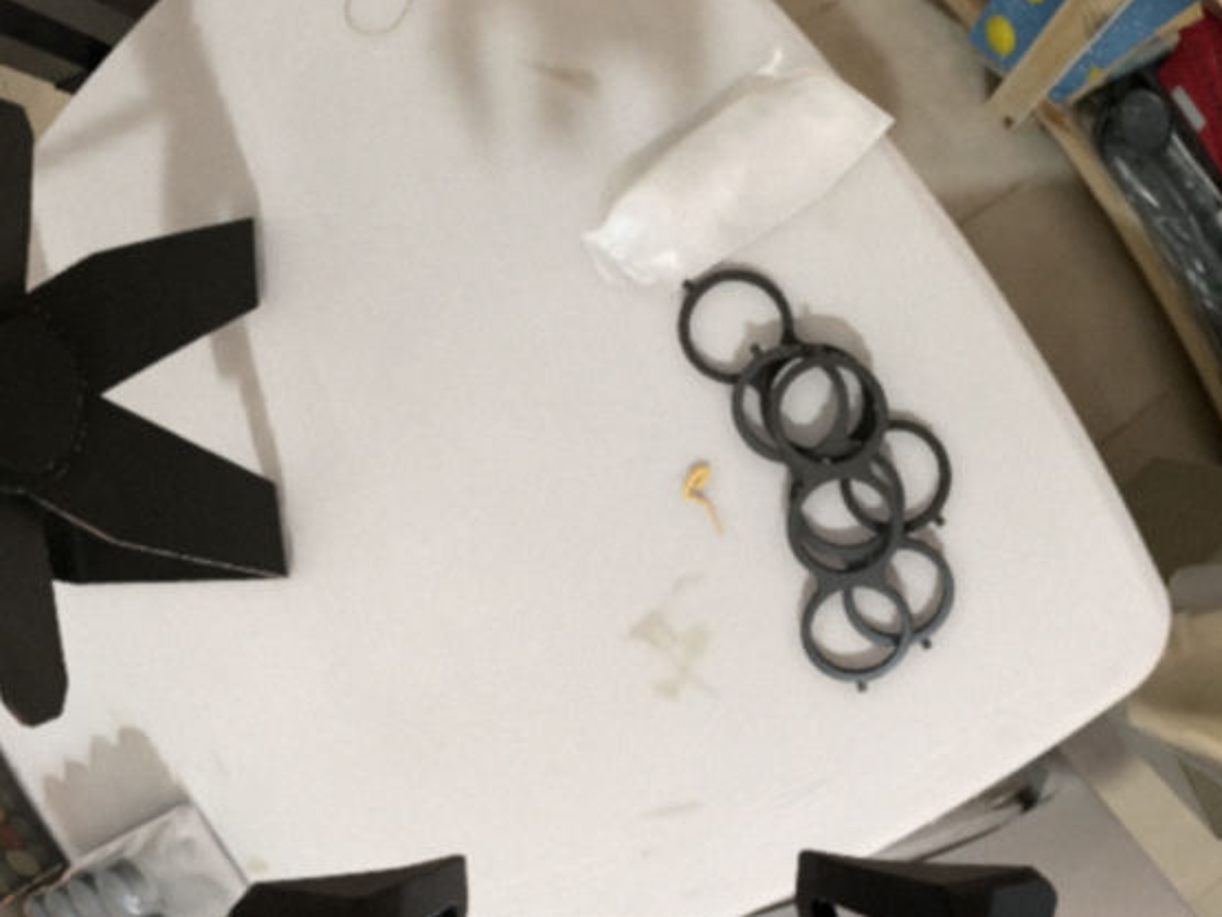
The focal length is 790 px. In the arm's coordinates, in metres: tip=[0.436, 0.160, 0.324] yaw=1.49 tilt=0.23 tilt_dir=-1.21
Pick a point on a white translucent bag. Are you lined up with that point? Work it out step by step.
White translucent bag: pixel (781, 117)
Going straight down, the gripper lands at: (708, 624)
Gap right in the picture ≈ 0.035 m
Gap up in the picture ≈ 0.246 m
Picture right, in the arm's axes = (cos(yaw), sin(yaw)) = (cos(1.49), sin(1.49)) = (0.081, 0.997)
Picture up, in the arm's axes = (-sin(yaw), cos(yaw)) = (-0.997, 0.081)
Move = gap right × picture right + gap up × picture up = 0.035 × (0.081, 0.997) + 0.246 × (-0.997, 0.081) = (-0.242, 0.055) m
New position = tip + move = (0.436, 0.160) + (-0.242, 0.055) = (0.194, 0.215) m
Length of the move = √((-0.242)² + 0.055²) = 0.248 m
Lined up (within 0.02 m)? 0.248 ≥ 0.02, so no
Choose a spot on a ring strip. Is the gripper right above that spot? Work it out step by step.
Ring strip: pixel (831, 473)
Going straight down, the gripper lands at: (708, 624)
Gap right in the picture ≈ 0.057 m
Gap up in the picture ≈ 0.079 m
Picture right, in the arm's axes = (cos(yaw), sin(yaw)) = (cos(1.49), sin(1.49)) = (0.081, 0.997)
Picture up, in the arm's axes = (-sin(yaw), cos(yaw)) = (-0.997, 0.081)
Move = gap right × picture right + gap up × picture up = 0.057 × (0.081, 0.997) + 0.079 × (-0.997, 0.081) = (-0.074, 0.063) m
New position = tip + move = (0.436, 0.160) + (-0.074, 0.063) = (0.362, 0.223) m
Length of the move = √((-0.074)² + 0.063²) = 0.097 m
Lined up (within 0.02 m)? 0.097 ≥ 0.02, so no
